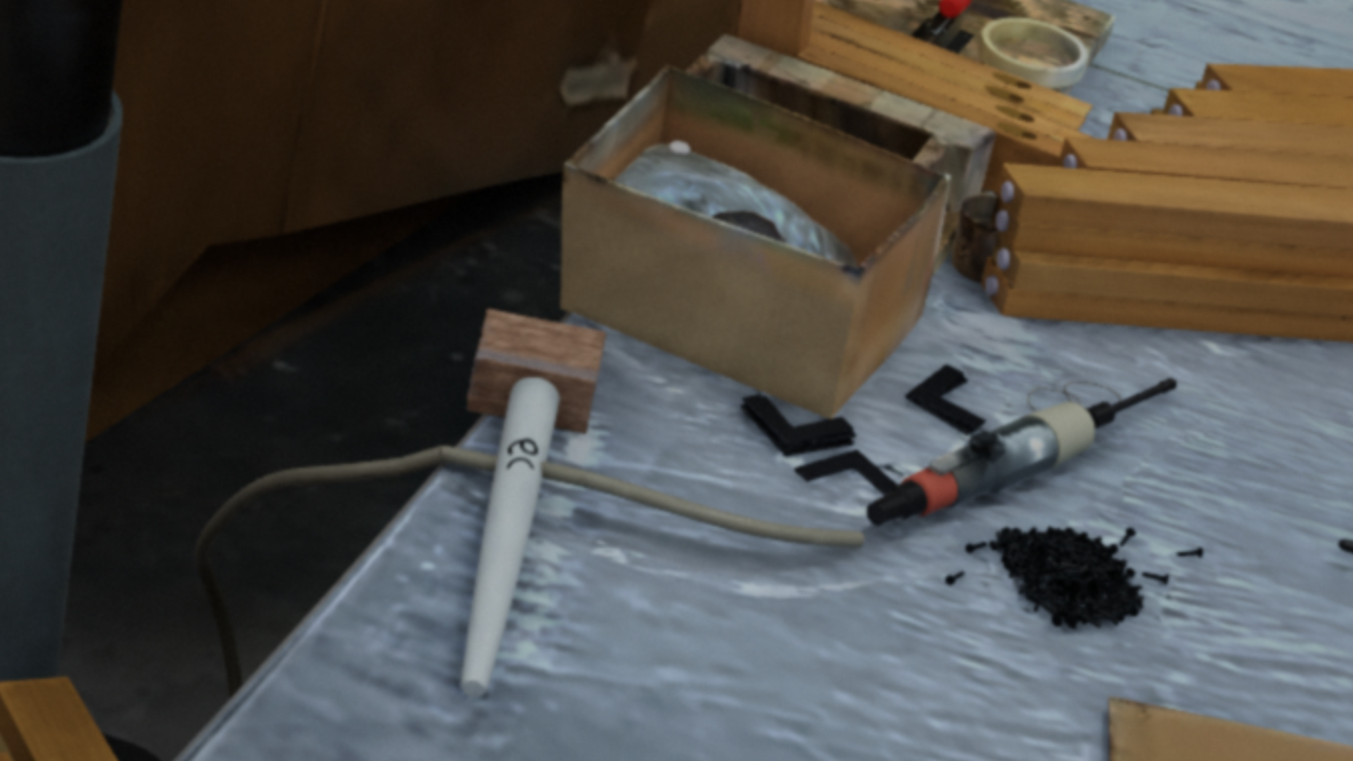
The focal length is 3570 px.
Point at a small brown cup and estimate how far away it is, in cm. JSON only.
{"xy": [980, 245], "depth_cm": 281.8}
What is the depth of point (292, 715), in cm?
225.7
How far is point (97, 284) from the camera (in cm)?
280.6
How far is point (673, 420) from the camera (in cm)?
260.6
